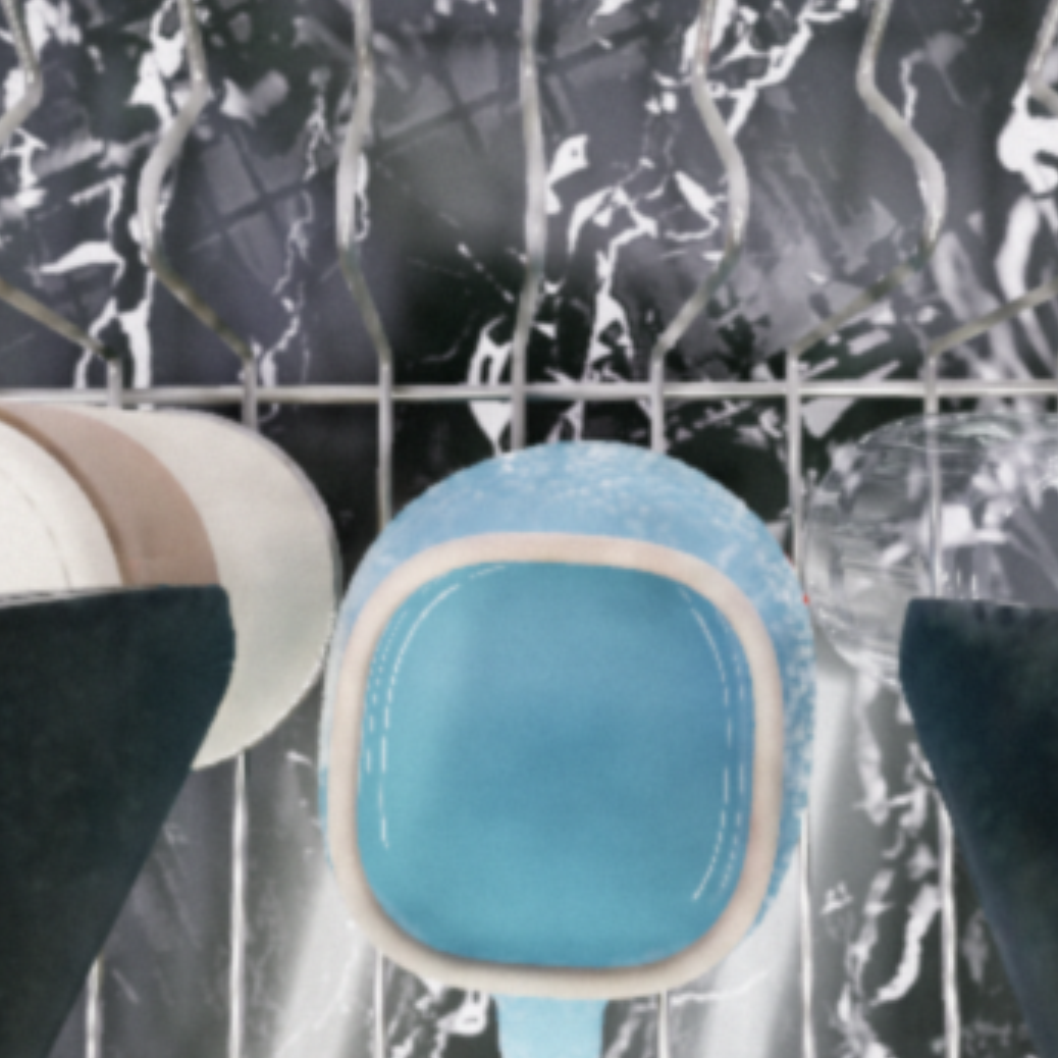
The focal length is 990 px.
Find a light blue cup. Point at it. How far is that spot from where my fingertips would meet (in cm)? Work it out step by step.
Where the fingertips would meet: at (552, 590), depth ≈ 11.7 cm
Light blue cup: at (573, 775), depth ≈ 11.1 cm
Forward = object depth − fingertip depth = 11.1 − 11.7 = -0.6 cm
Right of the fingertips ≈ 0.3 cm
Down from the fingertips ≈ 2.0 cm
Straight-line distance = √(forward² + right² + down²) = √((-0.6)² + 0.3² + 2.0²) = 2.1 cm
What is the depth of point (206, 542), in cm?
15.9
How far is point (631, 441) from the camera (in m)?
0.248
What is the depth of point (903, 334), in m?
0.250
